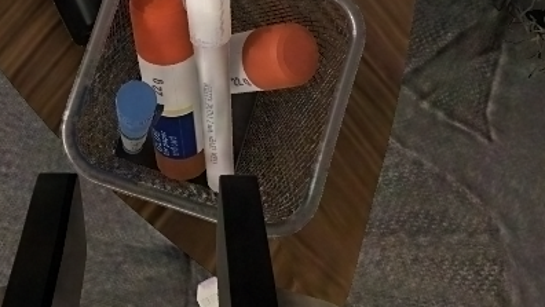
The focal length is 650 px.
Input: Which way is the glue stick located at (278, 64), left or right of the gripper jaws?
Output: right
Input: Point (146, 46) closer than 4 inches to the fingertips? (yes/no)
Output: no
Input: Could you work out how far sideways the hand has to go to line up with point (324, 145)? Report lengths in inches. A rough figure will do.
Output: 2 inches right
